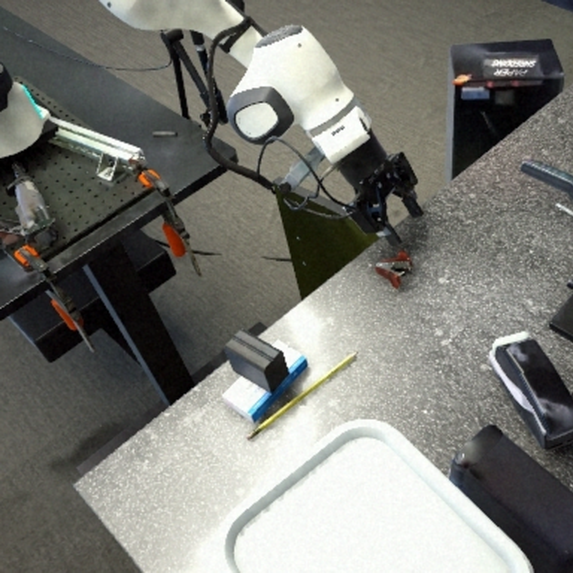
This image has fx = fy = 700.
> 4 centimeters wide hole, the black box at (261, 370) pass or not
no
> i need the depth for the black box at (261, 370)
89.5 centimeters
